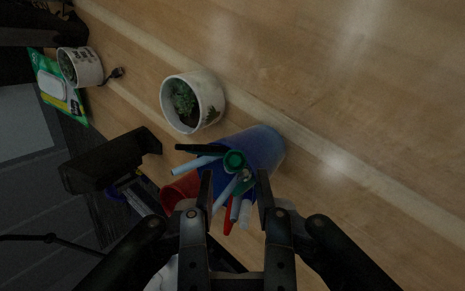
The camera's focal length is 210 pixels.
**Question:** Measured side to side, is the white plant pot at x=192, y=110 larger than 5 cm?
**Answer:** yes

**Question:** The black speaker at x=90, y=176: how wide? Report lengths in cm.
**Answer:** 6.9 cm

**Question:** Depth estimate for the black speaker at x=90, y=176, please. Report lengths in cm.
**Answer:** 33.6 cm

